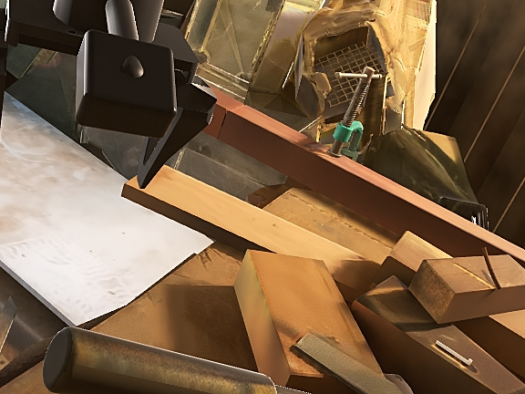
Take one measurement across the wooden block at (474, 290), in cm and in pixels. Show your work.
Actual size ≈ 5.6 cm
Edges: (469, 257), (479, 317)
Size in pixels = √((479 - 469)² + (317 - 257)²) = 61 px
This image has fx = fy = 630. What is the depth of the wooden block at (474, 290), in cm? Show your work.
Distance from the camera = focal length × actual size / size in pixels = 630 × 5.6 / 61 = 57.8 cm
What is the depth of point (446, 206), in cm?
171.1
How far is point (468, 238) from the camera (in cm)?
76.2
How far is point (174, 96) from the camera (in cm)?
28.8
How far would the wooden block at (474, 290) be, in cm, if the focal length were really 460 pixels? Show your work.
Distance from the camera = focal length × actual size / size in pixels = 460 × 5.6 / 61 = 42.2 cm
